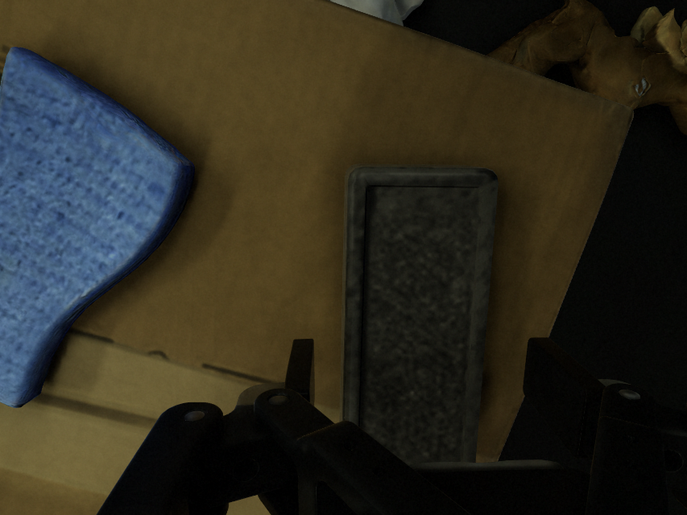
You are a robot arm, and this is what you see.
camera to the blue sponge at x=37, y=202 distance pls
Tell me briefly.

The blue sponge at x=37, y=202 sits 16.7 centimetres from the camera.

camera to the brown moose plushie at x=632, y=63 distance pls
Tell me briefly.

The brown moose plushie at x=632, y=63 sits 38.5 centimetres from the camera.

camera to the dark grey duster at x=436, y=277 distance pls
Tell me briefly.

The dark grey duster at x=436, y=277 sits 16.3 centimetres from the camera.

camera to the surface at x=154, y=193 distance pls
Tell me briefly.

The surface at x=154, y=193 sits 16.5 centimetres from the camera.

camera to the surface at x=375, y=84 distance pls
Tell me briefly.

The surface at x=375, y=84 sits 17.9 centimetres from the camera.

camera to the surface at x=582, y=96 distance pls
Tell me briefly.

The surface at x=582, y=96 sits 18.3 centimetres from the camera.

